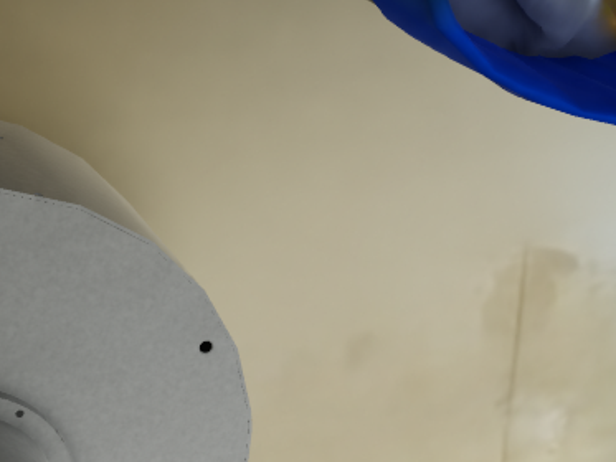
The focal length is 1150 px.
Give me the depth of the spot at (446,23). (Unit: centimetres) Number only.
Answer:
72.1
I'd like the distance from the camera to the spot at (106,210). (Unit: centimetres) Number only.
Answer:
90.4
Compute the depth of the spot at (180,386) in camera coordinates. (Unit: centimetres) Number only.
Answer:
95.3
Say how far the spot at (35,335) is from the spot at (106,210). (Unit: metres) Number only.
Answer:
0.110
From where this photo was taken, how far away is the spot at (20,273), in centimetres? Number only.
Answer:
86.0
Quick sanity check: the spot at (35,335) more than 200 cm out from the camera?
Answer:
nope
